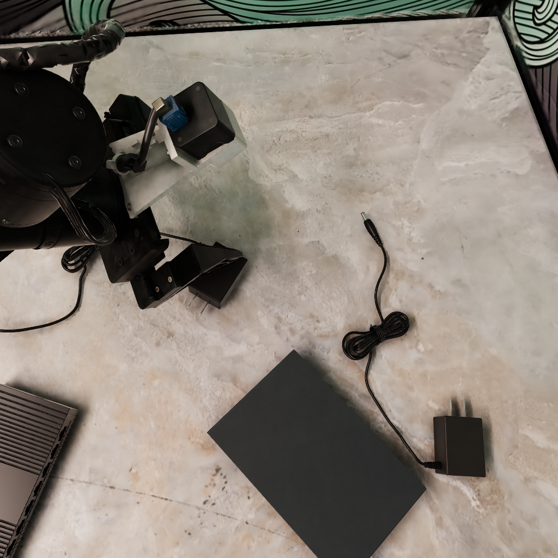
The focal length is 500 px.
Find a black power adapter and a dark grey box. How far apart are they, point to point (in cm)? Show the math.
Black power adapter: pixel (460, 448), depth ≈ 42.2 cm
Dark grey box: pixel (339, 467), depth ≈ 40.4 cm
Offset across the image ≈ 10.6 cm
Depth offset = 42.2 - 40.4 = 1.8 cm
Straight-line distance = sqrt(offset across the image^2 + depth offset^2) = sqrt(10.6^2 + 1.8^2) = 10.8 cm
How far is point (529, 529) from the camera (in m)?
0.433
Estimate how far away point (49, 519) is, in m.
0.393
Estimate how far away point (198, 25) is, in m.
0.619
